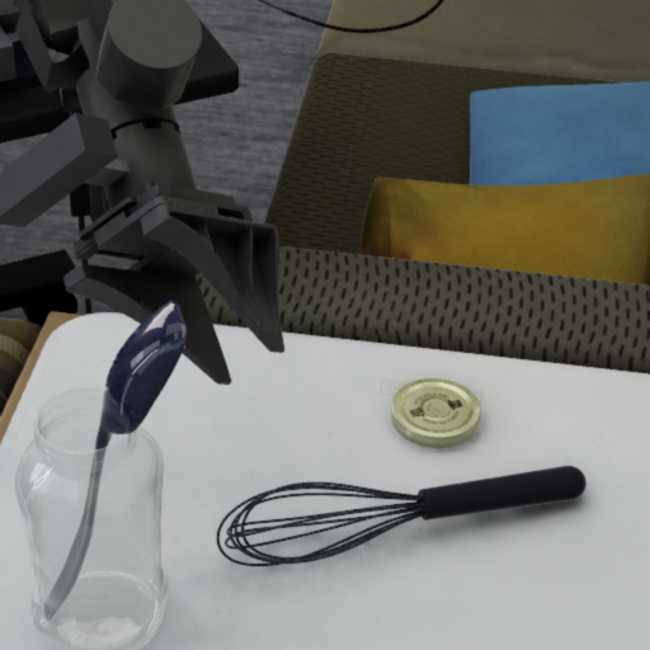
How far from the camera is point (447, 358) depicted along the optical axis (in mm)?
1269

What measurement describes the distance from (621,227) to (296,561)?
678mm

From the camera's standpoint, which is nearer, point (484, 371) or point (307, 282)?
point (484, 371)

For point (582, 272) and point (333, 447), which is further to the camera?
point (582, 272)

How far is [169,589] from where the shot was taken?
3.546 feet

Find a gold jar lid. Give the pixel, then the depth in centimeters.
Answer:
(417, 406), 121.0 centimeters

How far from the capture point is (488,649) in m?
1.049

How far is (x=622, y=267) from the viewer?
1.596 metres

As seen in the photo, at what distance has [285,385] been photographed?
1.240 m

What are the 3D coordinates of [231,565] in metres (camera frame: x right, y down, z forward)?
(-0.062, 0.160, 1.098)

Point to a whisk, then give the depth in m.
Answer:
[438, 507], 1.108 m

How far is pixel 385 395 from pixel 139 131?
1.025ft

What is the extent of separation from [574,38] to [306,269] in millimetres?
823

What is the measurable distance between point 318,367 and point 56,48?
0.334 m

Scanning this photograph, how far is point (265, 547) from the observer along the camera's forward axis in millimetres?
1112

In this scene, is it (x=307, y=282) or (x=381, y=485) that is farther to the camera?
(x=307, y=282)

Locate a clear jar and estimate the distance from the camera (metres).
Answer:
(113, 503), 0.947 metres

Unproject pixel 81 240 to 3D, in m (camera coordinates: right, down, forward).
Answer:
(-0.150, -0.052, 1.021)

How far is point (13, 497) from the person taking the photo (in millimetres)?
1142

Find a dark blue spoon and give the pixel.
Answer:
(133, 380)

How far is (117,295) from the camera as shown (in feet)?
3.368
